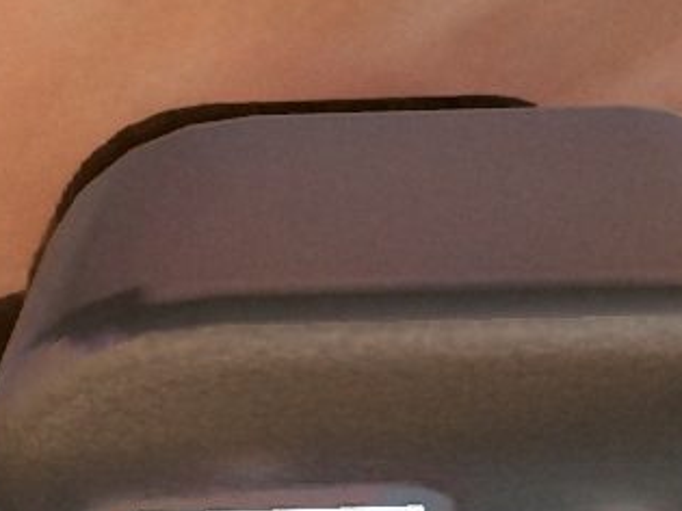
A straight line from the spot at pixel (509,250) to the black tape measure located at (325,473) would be 22 mm long.
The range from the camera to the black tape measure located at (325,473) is 77 mm.
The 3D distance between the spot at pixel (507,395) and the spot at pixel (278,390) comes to 16 mm.
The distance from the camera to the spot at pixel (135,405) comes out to 73 mm.
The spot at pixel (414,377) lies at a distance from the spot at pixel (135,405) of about 20 mm.
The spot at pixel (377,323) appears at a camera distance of 69 mm.
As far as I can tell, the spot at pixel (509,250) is 72 mm from the camera.
